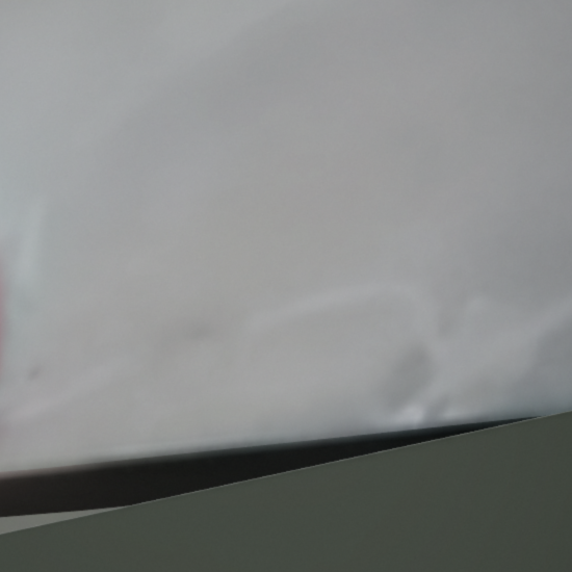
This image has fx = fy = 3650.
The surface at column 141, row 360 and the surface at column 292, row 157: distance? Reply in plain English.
The surface at column 292, row 157 lies at a distance from the surface at column 141, row 360 of about 0.1 m.

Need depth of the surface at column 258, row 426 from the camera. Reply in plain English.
From the lens, the surface at column 258, row 426 is about 1.3 m away.

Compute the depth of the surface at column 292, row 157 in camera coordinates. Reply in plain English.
The camera is separated from the surface at column 292, row 157 by 1.3 m.

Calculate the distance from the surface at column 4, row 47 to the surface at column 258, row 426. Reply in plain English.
The straight-line distance between the surface at column 4, row 47 and the surface at column 258, row 426 is 0.2 m.

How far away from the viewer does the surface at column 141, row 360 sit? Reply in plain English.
Along the camera's viewing axis, the surface at column 141, row 360 is 1.3 m out.

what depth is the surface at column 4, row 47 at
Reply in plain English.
The surface at column 4, row 47 sits 1.3 m from the camera.

